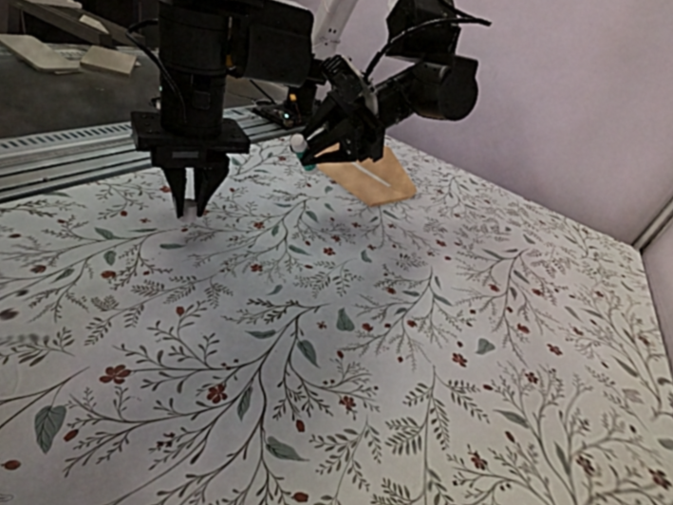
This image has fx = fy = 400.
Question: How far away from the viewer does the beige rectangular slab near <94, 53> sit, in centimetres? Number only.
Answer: 85.2

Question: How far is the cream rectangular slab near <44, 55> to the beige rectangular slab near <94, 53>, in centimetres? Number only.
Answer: 11.0

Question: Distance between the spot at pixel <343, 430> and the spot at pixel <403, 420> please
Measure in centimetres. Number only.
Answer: 5.6

